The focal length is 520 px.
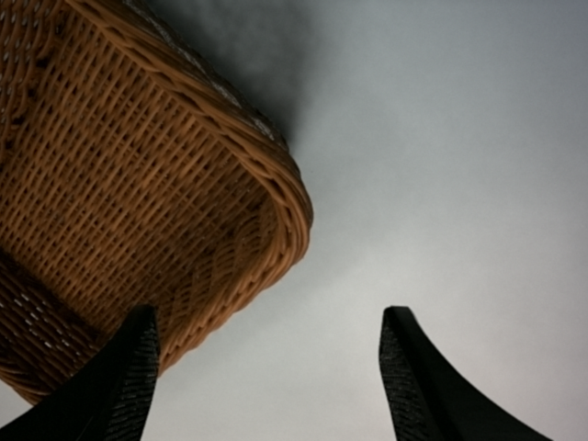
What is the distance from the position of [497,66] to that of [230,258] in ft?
0.55

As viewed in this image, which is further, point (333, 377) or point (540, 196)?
point (333, 377)

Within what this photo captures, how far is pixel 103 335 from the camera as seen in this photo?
1.343 feet

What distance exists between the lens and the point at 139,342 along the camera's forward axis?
136 mm

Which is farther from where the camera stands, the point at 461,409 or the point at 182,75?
the point at 182,75

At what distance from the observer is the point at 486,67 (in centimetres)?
22.5

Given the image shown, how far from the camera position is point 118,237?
346 millimetres

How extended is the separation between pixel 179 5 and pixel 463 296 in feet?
0.69

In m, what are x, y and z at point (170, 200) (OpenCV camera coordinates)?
(-0.075, -0.012, 0.314)

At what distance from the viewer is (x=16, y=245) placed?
1.257ft

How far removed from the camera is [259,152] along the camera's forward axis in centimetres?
19.9

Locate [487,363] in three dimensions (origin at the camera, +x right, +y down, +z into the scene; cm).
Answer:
(11.1, 8.2, 30.5)

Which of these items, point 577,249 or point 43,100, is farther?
point 43,100

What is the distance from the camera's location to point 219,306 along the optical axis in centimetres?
25.1

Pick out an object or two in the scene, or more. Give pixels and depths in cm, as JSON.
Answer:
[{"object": "brown wicker basket", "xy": [260, 260], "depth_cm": 22.9}]

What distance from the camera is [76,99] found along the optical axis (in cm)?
29.4

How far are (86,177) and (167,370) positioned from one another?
6.98 inches

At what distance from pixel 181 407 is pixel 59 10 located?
319 millimetres
